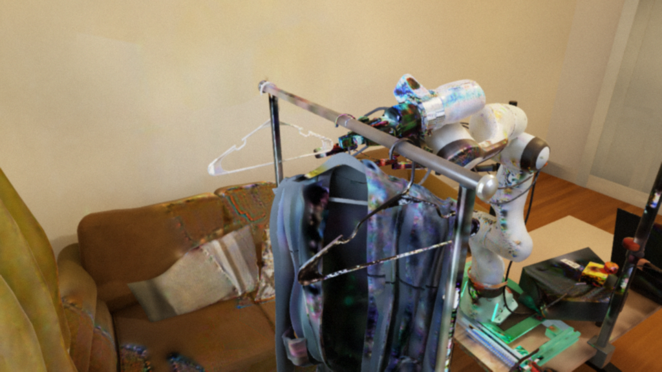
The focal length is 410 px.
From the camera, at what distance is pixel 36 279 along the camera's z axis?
1057 mm

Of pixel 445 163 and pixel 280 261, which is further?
pixel 280 261

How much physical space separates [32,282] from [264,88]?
0.775 m

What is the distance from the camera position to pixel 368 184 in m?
0.826

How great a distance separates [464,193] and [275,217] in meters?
0.482

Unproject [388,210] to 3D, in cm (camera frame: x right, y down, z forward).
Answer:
(11.7, 4.9, 83.3)

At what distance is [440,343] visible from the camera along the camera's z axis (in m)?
0.700

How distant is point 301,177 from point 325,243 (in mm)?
207

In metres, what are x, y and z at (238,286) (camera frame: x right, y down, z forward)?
(-0.466, 0.505, 2.072)

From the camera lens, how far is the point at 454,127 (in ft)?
3.078

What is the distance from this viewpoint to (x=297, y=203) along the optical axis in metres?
0.911

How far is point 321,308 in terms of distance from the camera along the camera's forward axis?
0.955m

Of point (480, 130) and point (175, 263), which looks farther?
point (175, 263)

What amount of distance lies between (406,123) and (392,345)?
528mm

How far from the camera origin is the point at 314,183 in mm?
881

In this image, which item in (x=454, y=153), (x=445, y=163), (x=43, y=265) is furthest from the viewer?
(x=43, y=265)

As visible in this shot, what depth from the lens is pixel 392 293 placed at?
2.976 ft
